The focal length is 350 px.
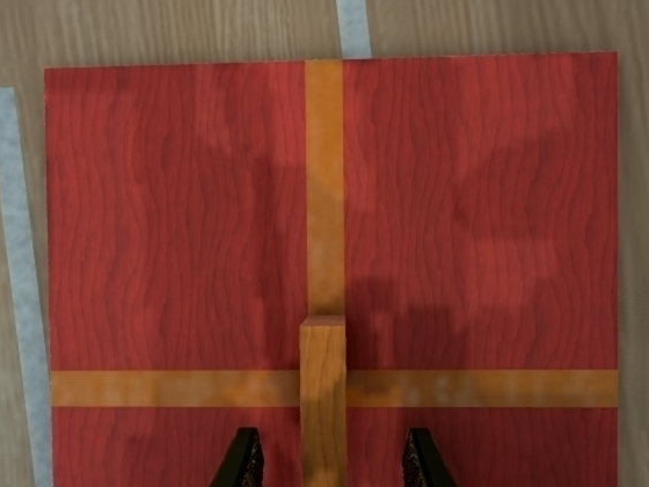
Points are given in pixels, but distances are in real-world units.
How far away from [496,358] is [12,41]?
0.811 feet

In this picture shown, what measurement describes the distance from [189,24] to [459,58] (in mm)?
116

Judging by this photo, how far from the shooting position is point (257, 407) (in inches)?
5.04

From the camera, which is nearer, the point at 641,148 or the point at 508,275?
the point at 508,275

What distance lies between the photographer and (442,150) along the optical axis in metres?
0.133

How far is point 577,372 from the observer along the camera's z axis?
4.84 inches

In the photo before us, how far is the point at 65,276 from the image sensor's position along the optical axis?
5.37 inches

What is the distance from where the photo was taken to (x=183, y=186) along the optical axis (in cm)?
13.7

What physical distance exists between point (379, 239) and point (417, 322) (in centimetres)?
3.5

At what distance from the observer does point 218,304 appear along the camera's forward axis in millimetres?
132

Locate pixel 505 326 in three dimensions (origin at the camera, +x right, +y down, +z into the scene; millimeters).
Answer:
(68, 32, 126)

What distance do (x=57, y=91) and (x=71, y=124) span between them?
0.046 feet

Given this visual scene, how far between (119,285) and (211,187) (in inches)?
2.05

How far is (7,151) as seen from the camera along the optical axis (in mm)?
163

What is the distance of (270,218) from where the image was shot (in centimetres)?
13.4

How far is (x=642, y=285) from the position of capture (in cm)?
14.4

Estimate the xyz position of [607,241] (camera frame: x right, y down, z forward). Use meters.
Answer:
(0.105, 0.000, 0.127)

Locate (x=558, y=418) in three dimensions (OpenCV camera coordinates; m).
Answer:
(0.088, 0.066, 0.122)

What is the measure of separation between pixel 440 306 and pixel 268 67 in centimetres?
11.1
